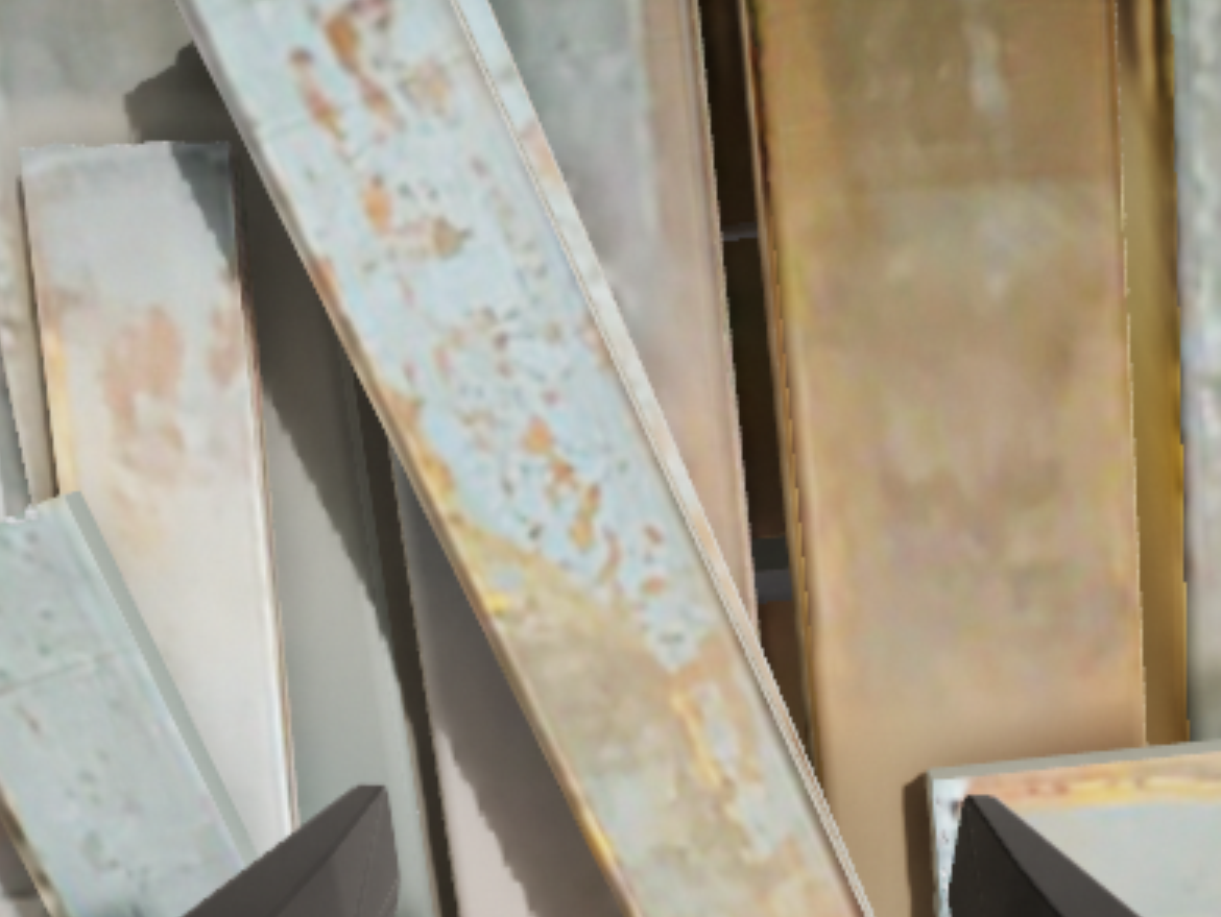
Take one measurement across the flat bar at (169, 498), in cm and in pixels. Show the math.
Physical size ≈ 3.6 cm
Edge pixels: (87, 506), (268, 490)
Size in the image = √((268 - 87)² + (506 - 490)²) = 182 px
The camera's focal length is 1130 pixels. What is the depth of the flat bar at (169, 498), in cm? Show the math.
Depth = focal length × physical size / size in the image = 1130 × 3.6 / 182 = 22.4 cm
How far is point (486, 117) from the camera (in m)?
0.19
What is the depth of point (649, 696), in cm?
20.8
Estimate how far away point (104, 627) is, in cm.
22.2
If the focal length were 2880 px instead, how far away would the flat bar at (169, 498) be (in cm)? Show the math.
Depth = focal length × physical size / size in the image = 2880 × 3.6 / 182 = 57.0 cm
